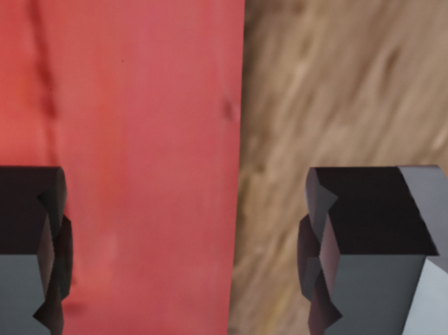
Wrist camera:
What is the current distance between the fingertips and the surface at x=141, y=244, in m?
~0.029 m.
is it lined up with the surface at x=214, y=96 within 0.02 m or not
Yep.
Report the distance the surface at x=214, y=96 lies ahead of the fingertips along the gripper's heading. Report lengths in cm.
~1.5 cm.
